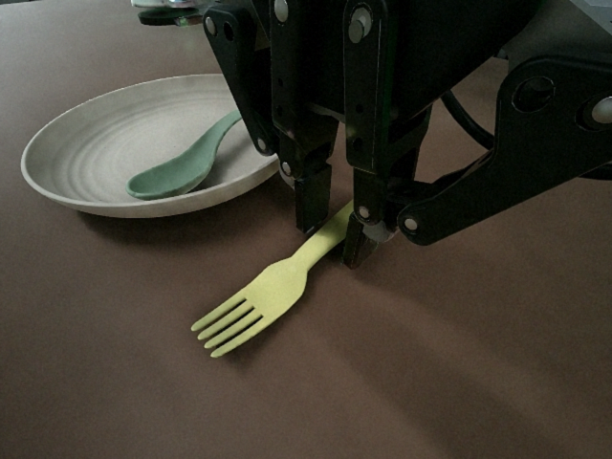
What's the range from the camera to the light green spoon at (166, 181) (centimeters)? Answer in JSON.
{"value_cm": 17}

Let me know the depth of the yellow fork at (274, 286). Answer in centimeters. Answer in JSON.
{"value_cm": 13}

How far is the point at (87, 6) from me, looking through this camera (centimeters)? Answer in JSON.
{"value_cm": 77}

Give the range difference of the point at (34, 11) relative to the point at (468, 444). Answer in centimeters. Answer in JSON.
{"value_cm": 62}

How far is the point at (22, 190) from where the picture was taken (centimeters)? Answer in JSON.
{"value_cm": 19}

